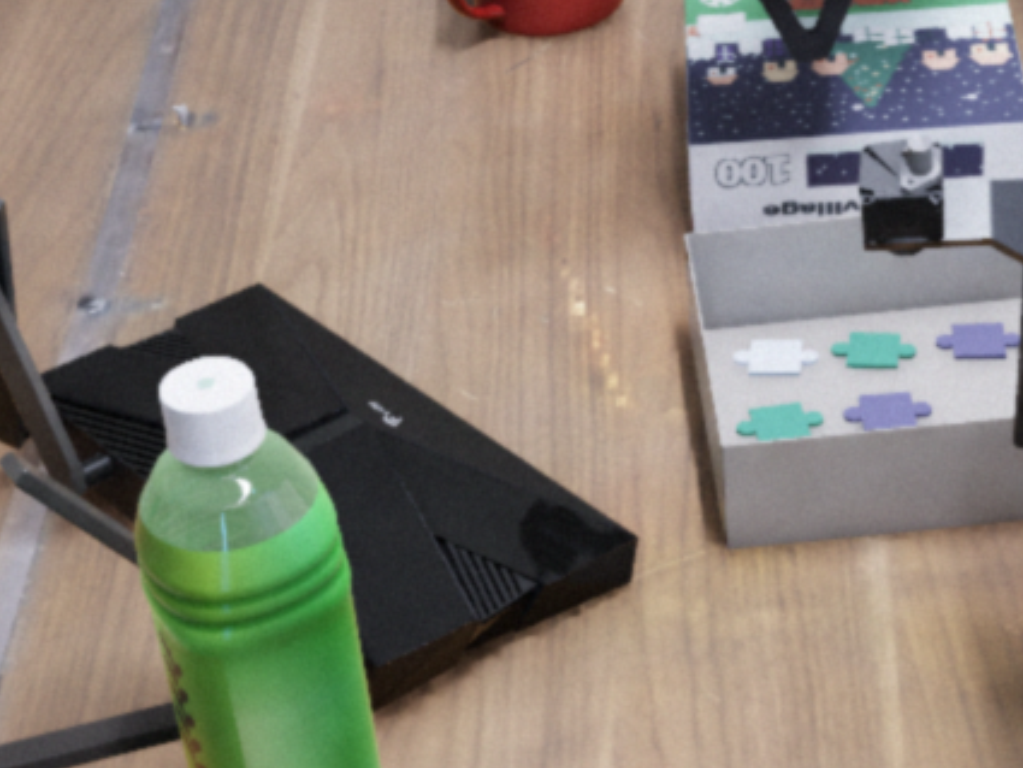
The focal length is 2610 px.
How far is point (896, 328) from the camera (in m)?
1.147
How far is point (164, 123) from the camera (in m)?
1.356
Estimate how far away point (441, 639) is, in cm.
98.0
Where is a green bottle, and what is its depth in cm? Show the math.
Location: (280, 757)
Endpoints: (171, 695), (360, 649)
Size in pixels = sqrt((360 - 171)^2 + (695 - 649)^2) = 195 px
True size ≈ 6.7 cm
Depth = focal length * true size / size in pixels = 2610 * 6.7 / 195 = 89.7 cm
